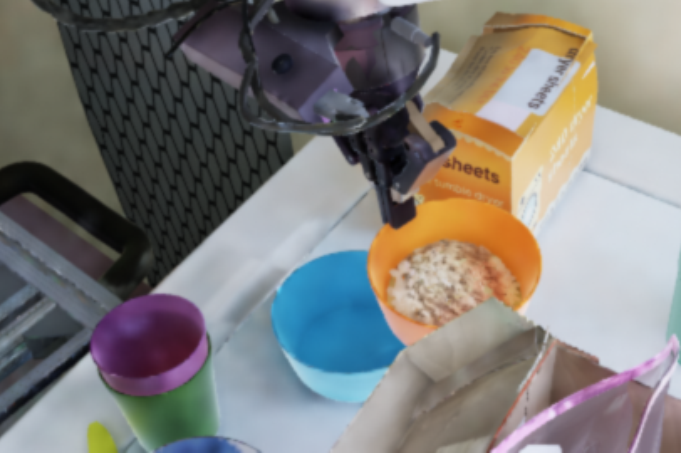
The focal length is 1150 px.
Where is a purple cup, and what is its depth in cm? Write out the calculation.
Location: (124, 348)
Edges: (92, 356), (206, 333)
Span in the image = sqrt((206 - 92)^2 + (356 - 333)^2) = 116 px
Real span ≈ 7.6 cm
Distance = focal length * real span / span in the image = 1150 * 7.6 / 116 = 75.3 cm
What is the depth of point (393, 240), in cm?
81.1
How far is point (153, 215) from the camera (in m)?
1.668
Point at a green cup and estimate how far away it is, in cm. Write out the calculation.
Location: (160, 420)
Edges: (122, 413), (214, 382)
Span in the image = sqrt((214 - 122)^2 + (413 - 382)^2) = 97 px
Real span ≈ 6.4 cm
Distance = focal length * real span / span in the image = 1150 * 6.4 / 97 = 75.9 cm
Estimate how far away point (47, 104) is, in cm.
180.8
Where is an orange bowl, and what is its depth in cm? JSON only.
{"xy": [482, 227], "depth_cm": 82.2}
